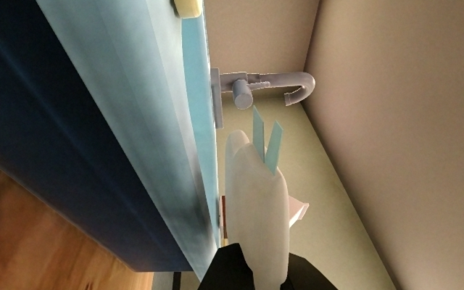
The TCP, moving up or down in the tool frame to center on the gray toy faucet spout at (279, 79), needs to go 12.8 centimeters up.
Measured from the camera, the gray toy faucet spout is 30.5 centimeters away.
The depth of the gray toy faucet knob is 27.7 centimeters.
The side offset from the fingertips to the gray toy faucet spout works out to 5.7 centimeters to the right.
